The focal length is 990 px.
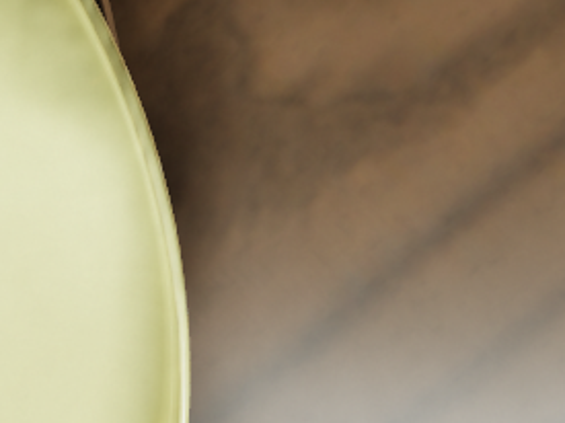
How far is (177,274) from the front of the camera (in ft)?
0.38

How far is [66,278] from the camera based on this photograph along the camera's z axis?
0.14 metres

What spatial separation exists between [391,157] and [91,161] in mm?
50

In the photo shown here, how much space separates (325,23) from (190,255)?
0.04 metres

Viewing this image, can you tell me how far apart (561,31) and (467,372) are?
5.5 centimetres

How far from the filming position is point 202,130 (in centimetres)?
16.2

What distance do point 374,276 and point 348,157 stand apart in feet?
0.07

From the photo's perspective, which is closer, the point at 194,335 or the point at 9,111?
the point at 9,111

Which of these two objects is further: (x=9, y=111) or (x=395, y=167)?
(x=395, y=167)

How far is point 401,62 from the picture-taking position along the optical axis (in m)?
0.16

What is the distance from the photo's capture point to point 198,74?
161mm

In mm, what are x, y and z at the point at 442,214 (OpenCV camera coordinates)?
(25, 1, 163)

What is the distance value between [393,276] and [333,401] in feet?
0.08

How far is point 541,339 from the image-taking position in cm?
16.6

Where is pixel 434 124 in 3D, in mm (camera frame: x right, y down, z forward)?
(23, -13, 160)

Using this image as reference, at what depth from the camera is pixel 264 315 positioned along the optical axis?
6.62 inches

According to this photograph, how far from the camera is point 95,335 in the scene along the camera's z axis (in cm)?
14.2

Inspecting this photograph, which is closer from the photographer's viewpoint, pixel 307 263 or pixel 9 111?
pixel 9 111

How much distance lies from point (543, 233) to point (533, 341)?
1.8 cm

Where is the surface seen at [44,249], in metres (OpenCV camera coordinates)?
(-0.034, 0.005, 0.141)

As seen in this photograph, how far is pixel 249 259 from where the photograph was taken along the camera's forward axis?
16.6cm
